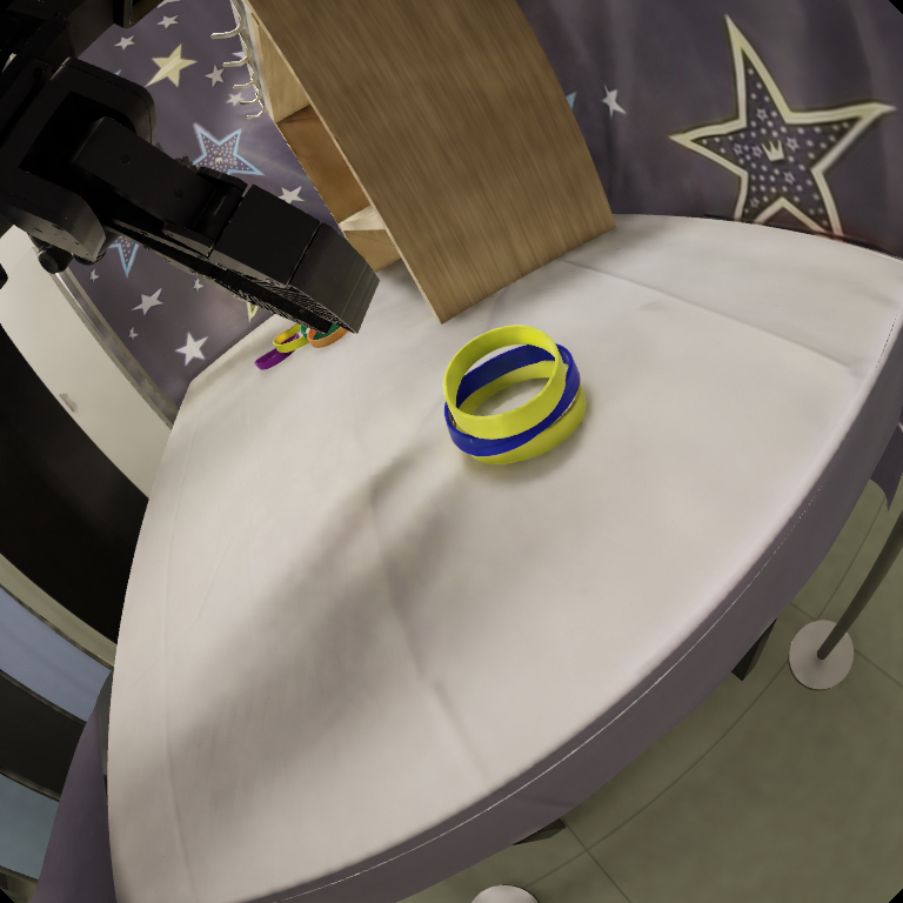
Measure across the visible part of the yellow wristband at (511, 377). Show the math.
Actual span ≈ 5.4 cm
Edge pixels: (449, 407), (560, 355)
Span in pixels = √((560 − 449)² + (407 − 355)²) = 123 px
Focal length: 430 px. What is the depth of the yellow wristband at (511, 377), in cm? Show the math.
Depth = focal length × actual span ÷ span in pixels = 430 × 5.4 ÷ 123 = 18.9 cm
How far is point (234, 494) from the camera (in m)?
0.31
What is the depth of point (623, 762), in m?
0.17
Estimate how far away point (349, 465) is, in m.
0.26
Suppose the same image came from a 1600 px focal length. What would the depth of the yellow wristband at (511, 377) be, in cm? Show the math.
Depth = focal length × actual span ÷ span in pixels = 1600 × 5.4 ÷ 123 = 70.2 cm
